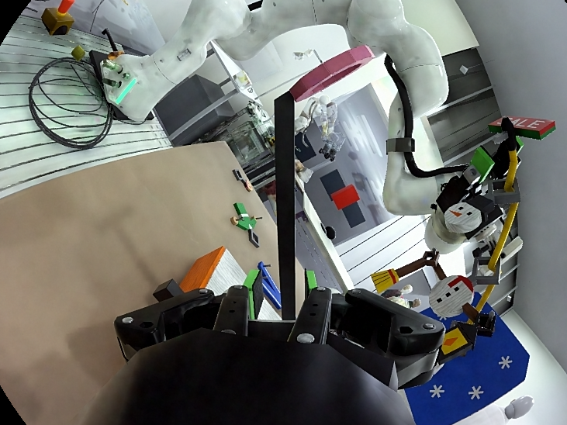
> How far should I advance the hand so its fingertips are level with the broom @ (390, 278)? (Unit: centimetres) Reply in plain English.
8.2 centimetres in the pointing direction.
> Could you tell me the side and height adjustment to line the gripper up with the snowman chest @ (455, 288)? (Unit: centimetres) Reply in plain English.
17.4 centimetres to the right and 2.6 centimetres down in the gripper frame.
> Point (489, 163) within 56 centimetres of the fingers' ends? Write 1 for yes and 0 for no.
1
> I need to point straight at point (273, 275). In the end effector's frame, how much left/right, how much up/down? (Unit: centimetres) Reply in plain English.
The alignment correction needed for point (273, 275) in the end effector's frame is 4.9 centimetres to the left and 11.1 centimetres down.
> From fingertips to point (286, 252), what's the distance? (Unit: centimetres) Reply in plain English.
About 2.5 centimetres straight-line.
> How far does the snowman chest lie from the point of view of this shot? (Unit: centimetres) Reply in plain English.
19.9 centimetres or so.
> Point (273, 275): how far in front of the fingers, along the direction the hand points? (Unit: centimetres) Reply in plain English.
38.0 centimetres or so.
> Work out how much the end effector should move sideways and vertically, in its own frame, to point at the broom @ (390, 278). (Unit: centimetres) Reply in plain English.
In the end effector's frame, pointing the fingers straight at the broom @ (390, 278) calls for a shift of 11.7 centimetres to the right and 2.4 centimetres down.
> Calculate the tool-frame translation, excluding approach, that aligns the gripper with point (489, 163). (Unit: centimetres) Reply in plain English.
To center point (489, 163) on the tool axis, the gripper moves 20.2 centimetres to the right and 10.3 centimetres up.
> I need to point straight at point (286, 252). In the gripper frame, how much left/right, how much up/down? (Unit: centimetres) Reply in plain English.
The sideways and vertical offset from the gripper's axis to point (286, 252) is 0.2 centimetres to the right and 2.4 centimetres up.
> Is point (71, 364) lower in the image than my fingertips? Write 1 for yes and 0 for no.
1.
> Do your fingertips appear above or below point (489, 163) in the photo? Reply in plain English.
The fingertips appear below point (489, 163) in the photo.
